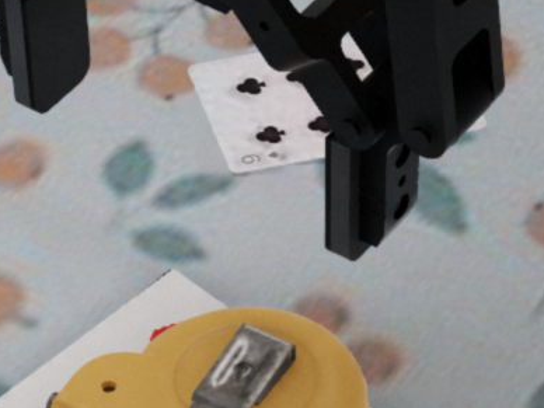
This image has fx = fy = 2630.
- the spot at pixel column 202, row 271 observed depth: 80.3 cm
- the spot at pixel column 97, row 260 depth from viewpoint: 80.8 cm
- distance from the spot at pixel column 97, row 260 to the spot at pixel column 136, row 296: 4.2 cm
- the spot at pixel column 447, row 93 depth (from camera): 55.3 cm
